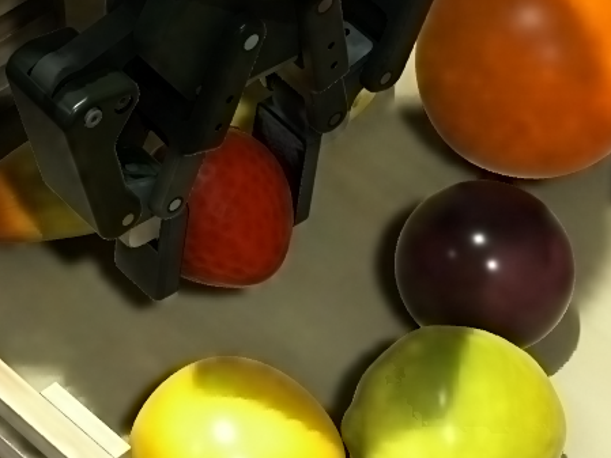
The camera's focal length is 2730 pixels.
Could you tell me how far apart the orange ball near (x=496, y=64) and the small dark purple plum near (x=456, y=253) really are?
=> About 0.067m, straight-line.
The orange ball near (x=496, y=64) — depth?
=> Looks like 0.804m.
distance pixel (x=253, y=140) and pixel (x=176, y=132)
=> Somewhere around 0.058m.
